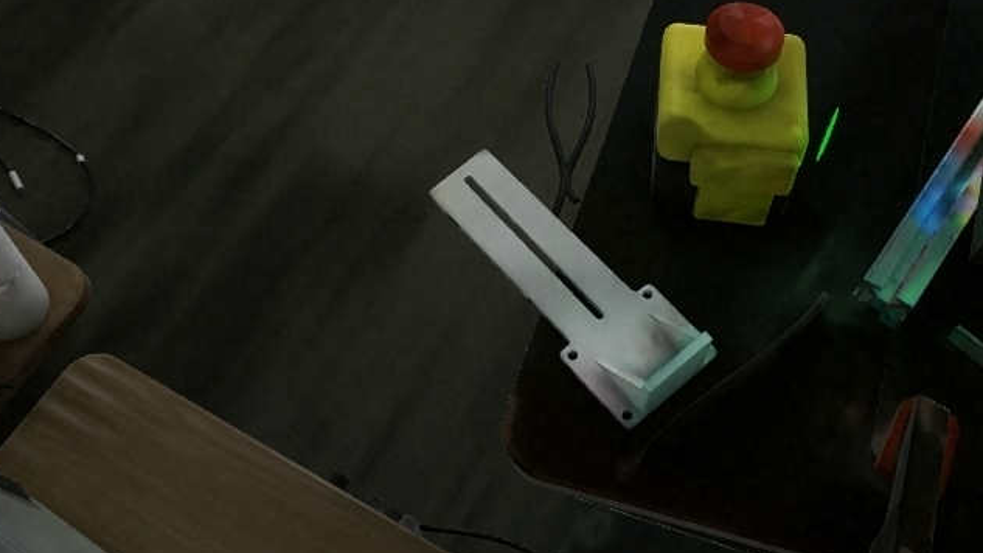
I'm wondering whether the emergency stop is less wide than 4.7 cm. (yes/no)
Answer:
No
Looking at this photo, what's the depth of the white bracket?
Answer:
42.1 cm.
